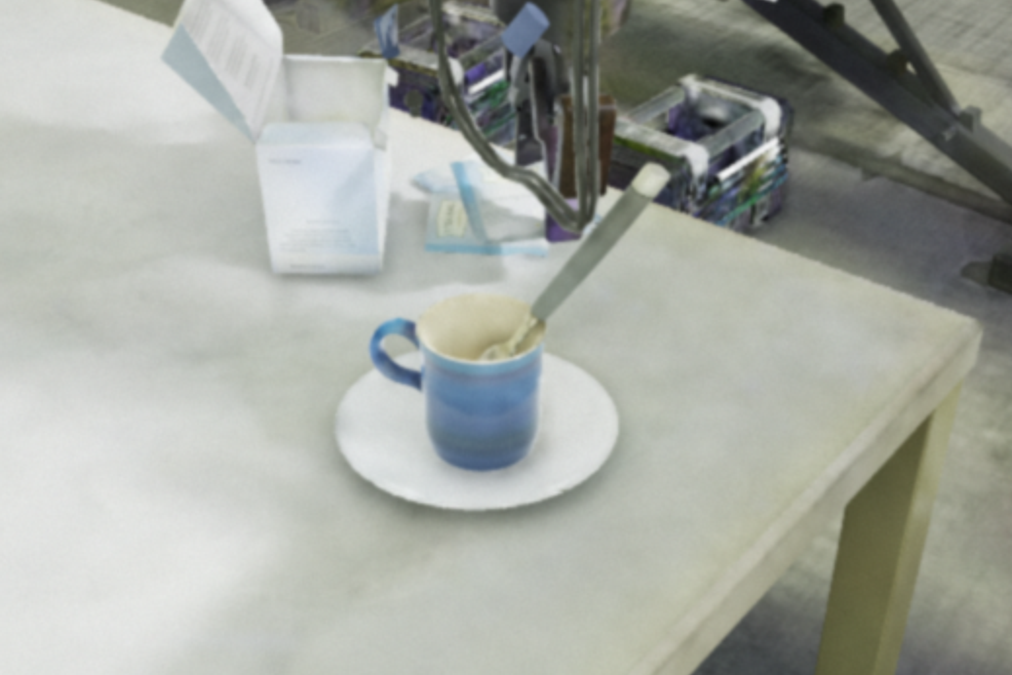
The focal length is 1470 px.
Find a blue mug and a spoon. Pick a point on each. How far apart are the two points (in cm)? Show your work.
Blue mug: pixel (457, 330), depth ≈ 71.8 cm
Spoon: pixel (646, 194), depth ≈ 66.6 cm
Difference in the image plane ≈ 10.8 cm
Depth difference = 71.8 − 66.6 = 5.2 cm
Straight-line distance = √(difference in the image plane² + depth difference²) = √(10.8² + 5.2²) = 12.0 cm
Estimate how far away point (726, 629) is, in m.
0.680
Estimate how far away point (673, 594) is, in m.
0.661
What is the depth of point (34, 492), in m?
0.694
